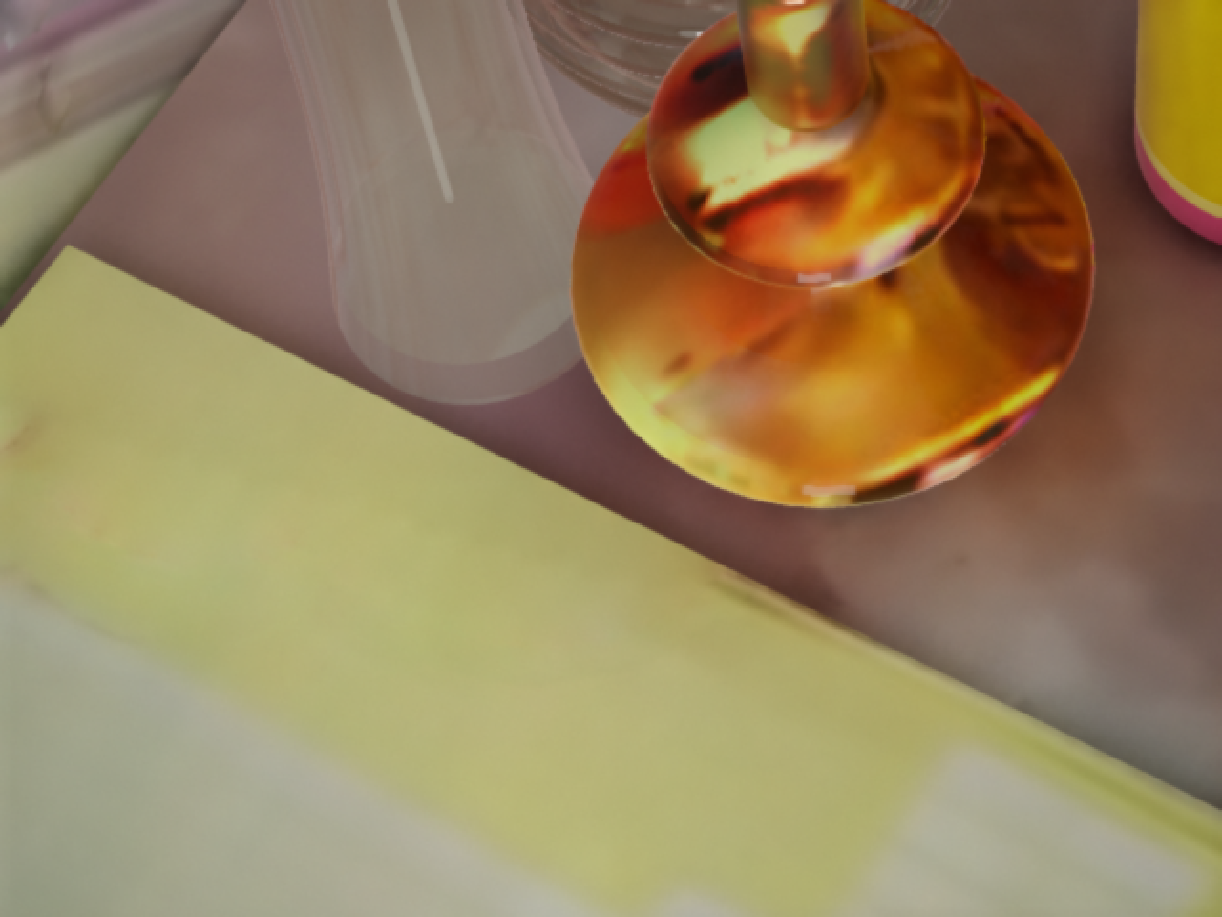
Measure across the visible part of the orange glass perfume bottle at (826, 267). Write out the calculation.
Real span ≈ 7.9 cm
Edges: (660, 452), (992, 85)
Span in the image = sqrt((992 - 660)^2 + (452 - 85)^2) = 495 px
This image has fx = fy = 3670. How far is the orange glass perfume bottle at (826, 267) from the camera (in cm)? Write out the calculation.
Depth = focal length * real span / span in the image = 3670 * 7.9 / 495 = 58.6 cm
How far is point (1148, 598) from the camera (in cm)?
58.7
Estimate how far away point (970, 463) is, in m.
0.552
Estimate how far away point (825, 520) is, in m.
0.599
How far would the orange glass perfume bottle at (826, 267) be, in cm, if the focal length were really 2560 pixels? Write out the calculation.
Depth = focal length * real span / span in the image = 2560 * 7.9 / 495 = 40.9 cm
